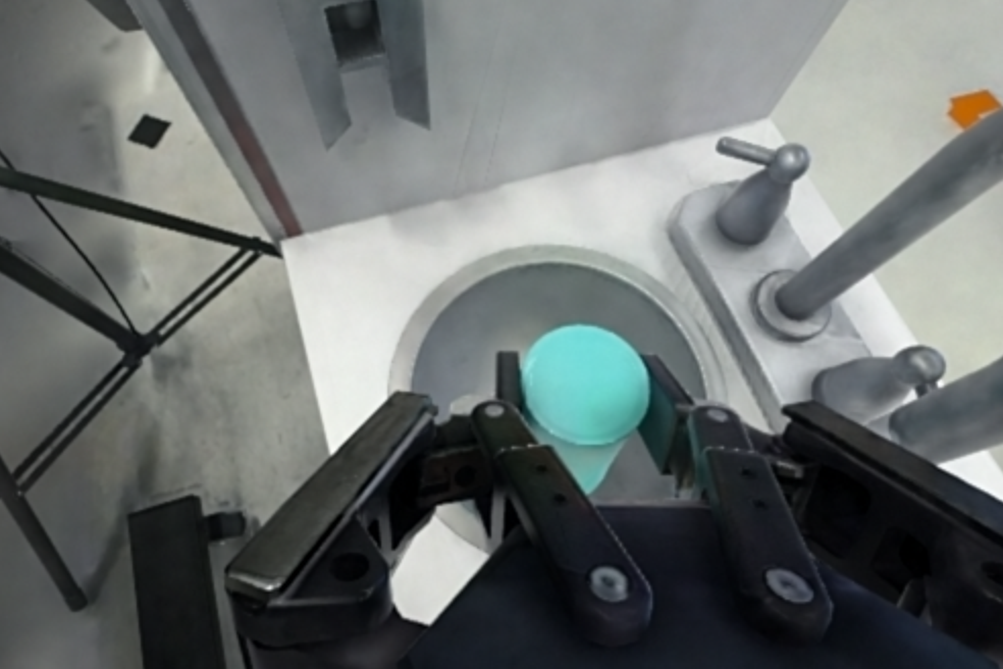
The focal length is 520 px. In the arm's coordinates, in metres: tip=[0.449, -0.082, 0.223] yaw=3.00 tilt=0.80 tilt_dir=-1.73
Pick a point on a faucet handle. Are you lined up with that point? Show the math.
Faucet handle: pixel (745, 209)
Going straight down, the gripper lands at: (526, 457)
Error right in the picture ≈ 0.096 m
Error up in the picture ≈ 0.105 m
Picture right, in the arm's axes = (cos(yaw), sin(yaw)) = (cos(3.00), sin(3.00)) = (-0.990, 0.141)
Picture up, in the arm's axes = (-sin(yaw), cos(yaw)) = (-0.141, -0.990)
Move = error right × picture right + error up × picture up = 0.096 × (-0.990, 0.141) + 0.105 × (-0.141, -0.990) = (-0.110, -0.090) m
Goal = tip + move = (0.449, -0.082) + (-0.110, -0.090) = (0.339, -0.172) m
Distance to move = √((-0.110)² + (-0.090)²) = 0.142 m
Lined up (within 0.02 m)? 0.142 ≥ 0.02, so no
